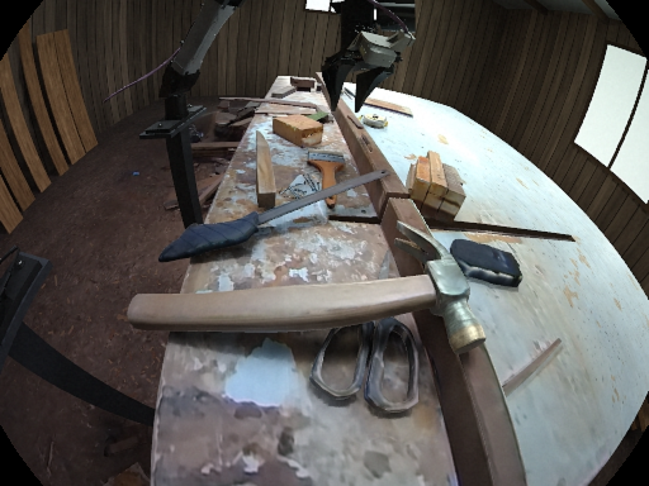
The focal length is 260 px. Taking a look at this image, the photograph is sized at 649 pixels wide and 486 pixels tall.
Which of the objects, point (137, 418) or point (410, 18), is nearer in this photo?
point (410, 18)

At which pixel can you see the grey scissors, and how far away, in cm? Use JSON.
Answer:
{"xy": [388, 324], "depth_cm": 21.9}

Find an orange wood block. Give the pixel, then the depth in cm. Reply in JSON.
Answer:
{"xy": [285, 128], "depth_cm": 50.1}

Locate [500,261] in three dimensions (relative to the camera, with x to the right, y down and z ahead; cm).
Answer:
(24.1, 2.5, 29.4)

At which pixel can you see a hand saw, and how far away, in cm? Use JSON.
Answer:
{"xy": [179, 249], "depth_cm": 24.6}

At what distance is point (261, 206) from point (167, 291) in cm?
103.4

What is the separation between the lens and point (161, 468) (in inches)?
4.20

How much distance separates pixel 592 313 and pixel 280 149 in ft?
2.25

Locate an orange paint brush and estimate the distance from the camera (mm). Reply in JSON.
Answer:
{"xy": [321, 157], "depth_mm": 443}

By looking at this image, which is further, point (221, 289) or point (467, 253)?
point (467, 253)

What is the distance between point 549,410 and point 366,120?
0.75 m

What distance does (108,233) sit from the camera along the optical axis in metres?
1.20

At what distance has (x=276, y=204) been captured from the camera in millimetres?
346

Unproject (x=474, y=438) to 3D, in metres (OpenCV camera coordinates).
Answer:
(0.109, 0.141, 0.124)

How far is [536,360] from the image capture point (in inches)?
8.04

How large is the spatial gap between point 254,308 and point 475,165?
717mm

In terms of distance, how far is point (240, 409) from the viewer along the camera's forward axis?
0.16 m

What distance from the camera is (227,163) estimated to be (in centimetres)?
161.3

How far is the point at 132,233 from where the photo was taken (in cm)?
125.4

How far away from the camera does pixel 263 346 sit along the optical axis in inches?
7.93

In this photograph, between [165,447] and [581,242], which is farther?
[581,242]
